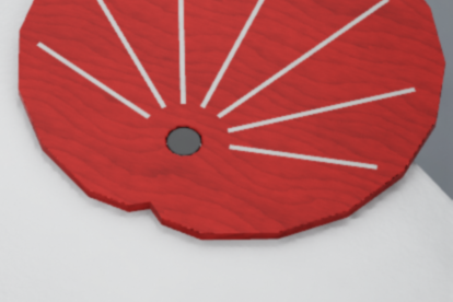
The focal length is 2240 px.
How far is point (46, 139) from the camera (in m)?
0.88
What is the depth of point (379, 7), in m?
0.93
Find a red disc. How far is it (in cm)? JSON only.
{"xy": [279, 108], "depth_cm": 89.1}
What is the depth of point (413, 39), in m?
0.91
